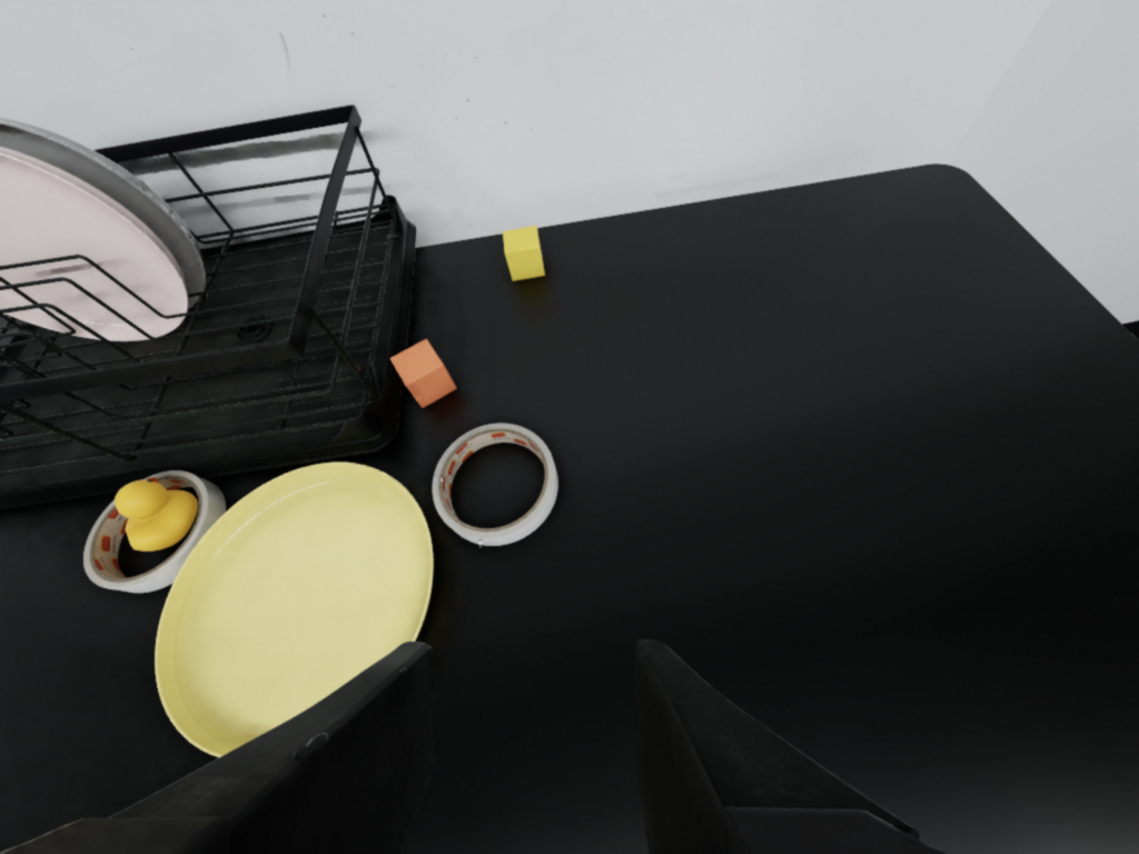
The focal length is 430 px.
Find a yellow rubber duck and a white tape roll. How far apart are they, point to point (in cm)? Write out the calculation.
Yellow rubber duck: at (166, 519), depth ≈ 32.2 cm
White tape roll: at (534, 520), depth ≈ 29.9 cm
Offset across the image ≈ 27.7 cm
Depth offset = 32.2 − 29.9 = 2.3 cm
Total distance = √(offset across the image² + depth offset²) = √(27.7² + 2.3²) = 27.8 cm
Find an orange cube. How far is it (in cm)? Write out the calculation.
Position in the image: (419, 357)
Opposite edges: (408, 348), (438, 399)
Apparent size = √((438 − 408)² + (399 − 348)²) = 59 px
Actual size ≈ 4.9 cm
Distance from the camera = focal length × actual size / apparent size = 430 × 4.9 / 59 = 35.7 cm
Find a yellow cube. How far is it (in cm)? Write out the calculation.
Position in the image: (526, 255)
Opposite edges: (518, 229), (527, 278)
Apparent size = √((527 − 518)² + (278 − 229)²) = 50 px
Actual size ≈ 4.7 cm
Distance from the camera = focal length × actual size / apparent size = 430 × 4.7 / 50 = 40.4 cm
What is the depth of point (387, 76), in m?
0.412
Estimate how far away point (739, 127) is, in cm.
51.0
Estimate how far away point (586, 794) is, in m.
0.238
